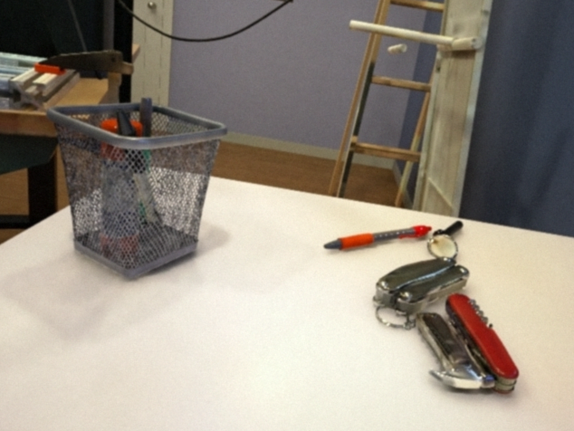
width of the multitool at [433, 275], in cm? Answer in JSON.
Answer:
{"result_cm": 3.7}
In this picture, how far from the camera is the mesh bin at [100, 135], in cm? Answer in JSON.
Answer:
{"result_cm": 27.8}
